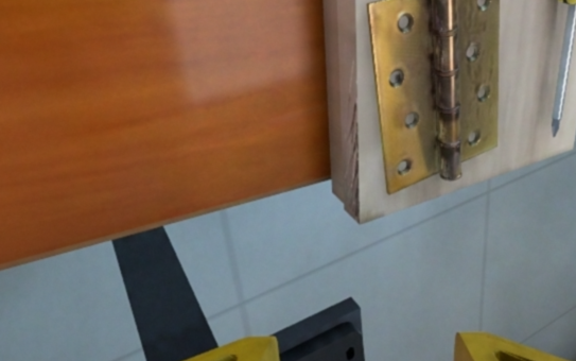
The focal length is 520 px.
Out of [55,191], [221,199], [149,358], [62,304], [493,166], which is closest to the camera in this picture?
[55,191]

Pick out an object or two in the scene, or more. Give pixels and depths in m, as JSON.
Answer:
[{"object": "brass door hinge", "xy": [429, 86], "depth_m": 0.252}]

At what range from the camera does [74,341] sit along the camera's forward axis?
115.1 cm

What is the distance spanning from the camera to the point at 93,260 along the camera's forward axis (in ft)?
3.582

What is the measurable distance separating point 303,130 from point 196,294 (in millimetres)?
1012

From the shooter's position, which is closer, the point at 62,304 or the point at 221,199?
the point at 221,199

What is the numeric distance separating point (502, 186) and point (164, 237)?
133.8 centimetres

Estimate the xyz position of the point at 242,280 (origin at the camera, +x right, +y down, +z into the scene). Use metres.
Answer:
(-0.098, 0.229, 1.271)

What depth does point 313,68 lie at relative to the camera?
26.4cm

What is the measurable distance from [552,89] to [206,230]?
94.9cm

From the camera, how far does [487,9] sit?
0.245 meters

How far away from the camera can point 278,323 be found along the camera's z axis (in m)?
1.380

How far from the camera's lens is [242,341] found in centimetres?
8.9

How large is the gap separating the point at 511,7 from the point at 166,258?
0.326m

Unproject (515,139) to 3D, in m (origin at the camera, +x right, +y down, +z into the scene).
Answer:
(0.137, -0.024, 0.299)

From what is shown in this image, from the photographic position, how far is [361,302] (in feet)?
4.884

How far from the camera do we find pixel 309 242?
4.302 feet

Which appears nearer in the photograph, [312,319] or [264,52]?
[264,52]
